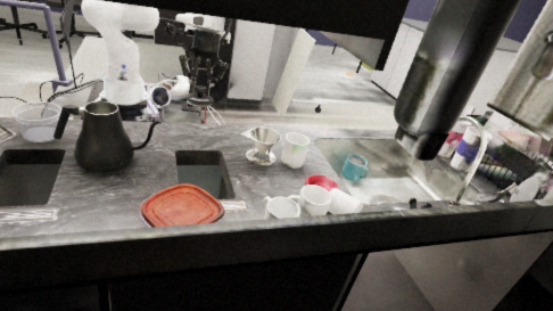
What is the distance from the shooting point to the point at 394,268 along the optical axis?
73.43 inches

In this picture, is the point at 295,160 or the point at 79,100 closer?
the point at 295,160

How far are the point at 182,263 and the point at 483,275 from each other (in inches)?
52.12

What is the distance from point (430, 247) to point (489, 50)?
1323 millimetres

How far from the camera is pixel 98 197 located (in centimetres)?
83.2

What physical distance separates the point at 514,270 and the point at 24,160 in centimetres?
170.9

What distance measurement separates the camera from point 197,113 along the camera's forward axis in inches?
61.96

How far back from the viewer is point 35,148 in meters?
0.941

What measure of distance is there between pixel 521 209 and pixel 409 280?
0.966m

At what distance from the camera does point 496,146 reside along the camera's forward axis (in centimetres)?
126.6

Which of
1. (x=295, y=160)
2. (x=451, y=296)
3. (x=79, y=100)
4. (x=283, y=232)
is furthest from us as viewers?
(x=451, y=296)

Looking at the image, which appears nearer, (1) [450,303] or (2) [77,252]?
(2) [77,252]

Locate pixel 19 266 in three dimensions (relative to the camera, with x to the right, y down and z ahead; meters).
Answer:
(-0.440, 0.189, 0.584)

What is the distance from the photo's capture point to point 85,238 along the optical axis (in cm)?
60.8

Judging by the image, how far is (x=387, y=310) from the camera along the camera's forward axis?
1627mm

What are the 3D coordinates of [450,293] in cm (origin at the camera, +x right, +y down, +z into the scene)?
(80.8, 64.1, 160.0)

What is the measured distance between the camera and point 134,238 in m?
0.629
